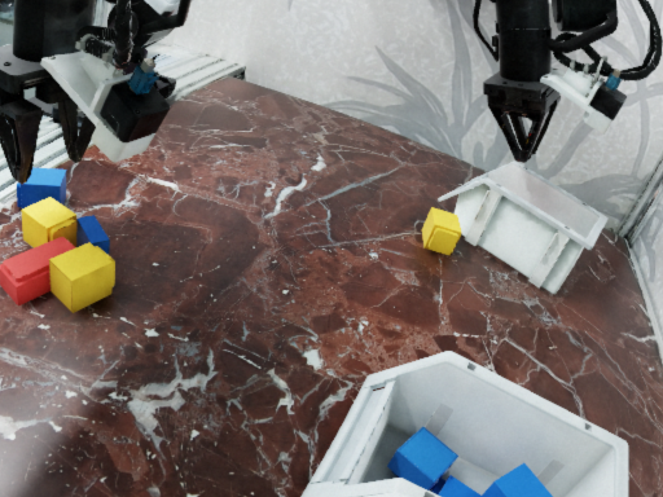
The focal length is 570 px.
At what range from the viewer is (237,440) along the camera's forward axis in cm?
34.4

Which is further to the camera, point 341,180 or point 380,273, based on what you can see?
point 341,180

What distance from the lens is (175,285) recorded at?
1.474 feet

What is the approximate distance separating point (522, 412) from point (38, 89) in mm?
391

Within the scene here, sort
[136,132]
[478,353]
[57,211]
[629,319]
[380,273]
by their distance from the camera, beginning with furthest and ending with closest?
[629,319] > [380,273] > [478,353] > [57,211] > [136,132]

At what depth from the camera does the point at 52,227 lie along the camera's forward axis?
420 mm

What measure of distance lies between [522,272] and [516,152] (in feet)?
0.460

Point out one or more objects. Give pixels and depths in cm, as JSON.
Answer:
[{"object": "red long toy brick", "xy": [31, 278], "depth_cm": 38.2}]

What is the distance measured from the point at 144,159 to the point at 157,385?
0.325 metres

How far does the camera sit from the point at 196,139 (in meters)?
0.681

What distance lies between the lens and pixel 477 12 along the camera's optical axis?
1.834ft

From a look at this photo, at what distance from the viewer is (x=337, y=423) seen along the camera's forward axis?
1.242 ft

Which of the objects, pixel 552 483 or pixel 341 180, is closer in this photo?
pixel 552 483

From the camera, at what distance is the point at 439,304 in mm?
532

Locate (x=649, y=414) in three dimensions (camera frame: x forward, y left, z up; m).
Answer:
(0.486, -0.320, -0.155)

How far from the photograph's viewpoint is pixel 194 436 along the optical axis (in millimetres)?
336

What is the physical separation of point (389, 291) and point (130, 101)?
0.975 feet

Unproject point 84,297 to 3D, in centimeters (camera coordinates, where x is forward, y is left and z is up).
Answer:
(39.5, 18.4, -3.3)
